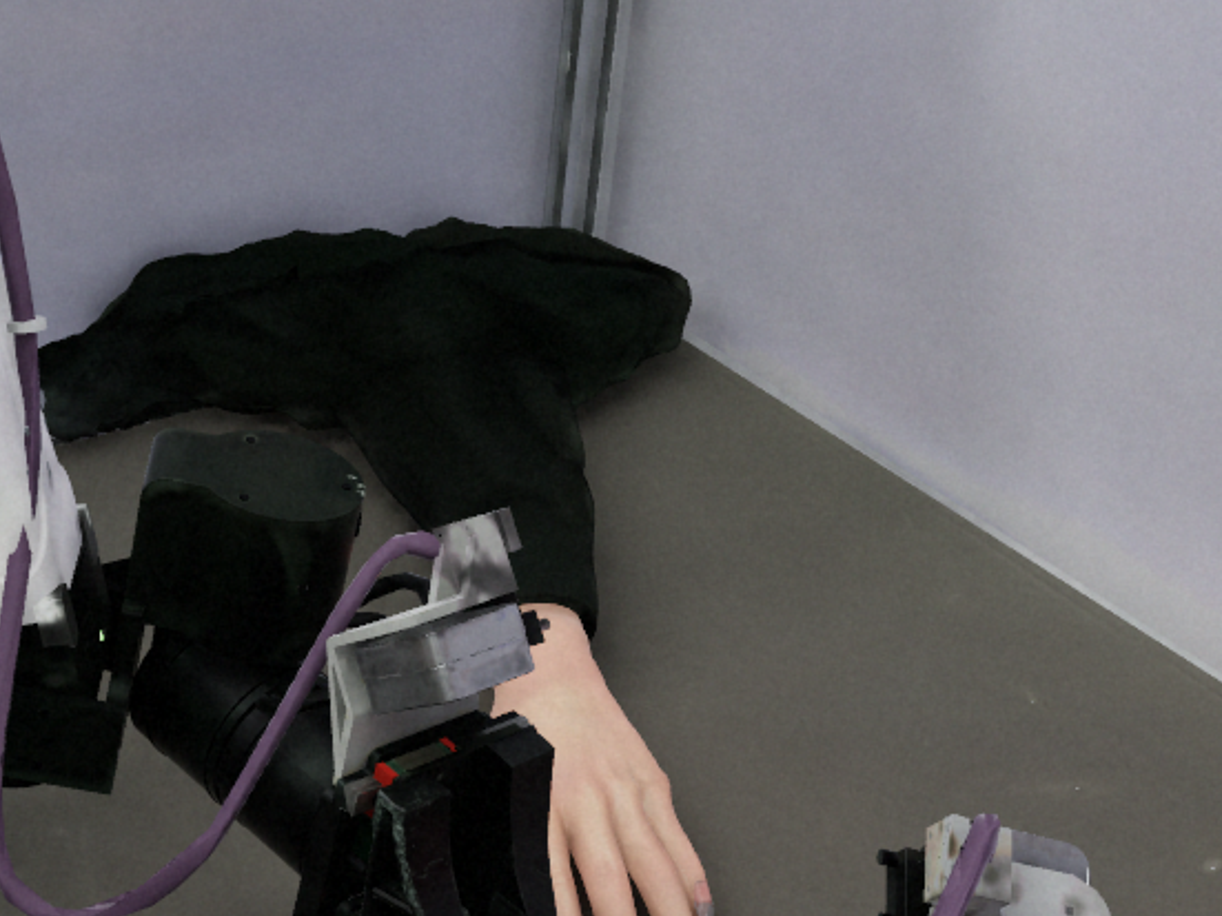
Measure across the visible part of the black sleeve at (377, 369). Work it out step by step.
Actual size: about 28.8 cm
Endpoints: (57, 341), (605, 390)
Apparent size = sqrt((605 - 57)^2 + (390 - 341)^2) = 550 px
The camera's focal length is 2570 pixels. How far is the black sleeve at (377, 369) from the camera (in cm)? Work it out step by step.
Distance from the camera = focal length * actual size / apparent size = 2570 * 28.8 / 550 = 134.6 cm
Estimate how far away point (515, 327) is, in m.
1.357
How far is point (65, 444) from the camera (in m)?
1.312
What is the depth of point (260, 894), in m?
1.043
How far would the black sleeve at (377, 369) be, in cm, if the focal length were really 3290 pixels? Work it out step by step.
Distance from the camera = focal length * actual size / apparent size = 3290 * 28.8 / 550 = 172.3 cm
